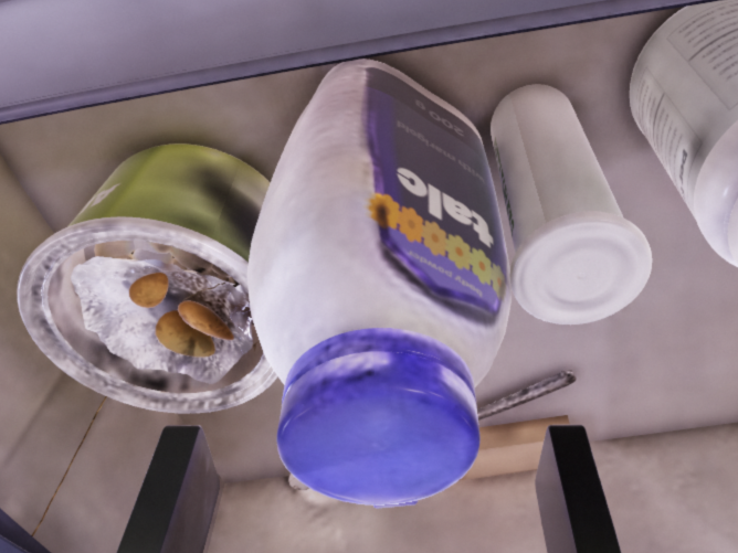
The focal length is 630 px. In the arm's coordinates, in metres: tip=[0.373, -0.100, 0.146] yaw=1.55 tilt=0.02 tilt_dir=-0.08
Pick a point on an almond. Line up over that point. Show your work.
Almond: pixel (197, 320)
Going straight down, the gripper lands at: (391, 149)
Gap right in the image ≈ -0.064 m
Gap up in the image ≈ -0.034 m
Image right, in the arm's axes = (cos(yaw), sin(yaw)) = (cos(1.55), sin(1.55)) = (0.021, 1.000)
Image up, in the arm's axes = (-sin(yaw), cos(yaw)) = (-1.000, 0.021)
Move = gap right × image right + gap up × image up = -0.064 × (0.021, 1.000) + (-0.034) × (-1.000, 0.021) = (0.033, -0.065) m
Goal = tip + move = (0.373, -0.100) + (0.033, -0.065) = (0.406, -0.165) m
Length of the move = √(0.033² + (-0.065)²) = 0.073 m
Lined up to begin with (within 0.02 m)? 0.073 ≥ 0.02, so no
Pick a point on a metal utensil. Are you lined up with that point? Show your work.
Metal utensil: pixel (558, 380)
Going straight down, the gripper lands at: (391, 149)
Gap right in the image ≈ 0.080 m
Gap up in the image ≈ -0.121 m
Image right, in the arm's axes = (cos(yaw), sin(yaw)) = (cos(1.55), sin(1.55)) = (0.021, 1.000)
Image up, in the arm's axes = (-sin(yaw), cos(yaw)) = (-1.000, 0.021)
Move = gap right × image right + gap up × image up = 0.080 × (0.021, 1.000) + (-0.121) × (-1.000, 0.021) = (0.123, 0.077) m
Goal = tip + move = (0.373, -0.100) + (0.123, 0.077) = (0.496, -0.023) m
Length of the move = √(0.123² + 0.077²) = 0.145 m
Lined up (within 0.02 m)? 0.145 ≥ 0.02, so no
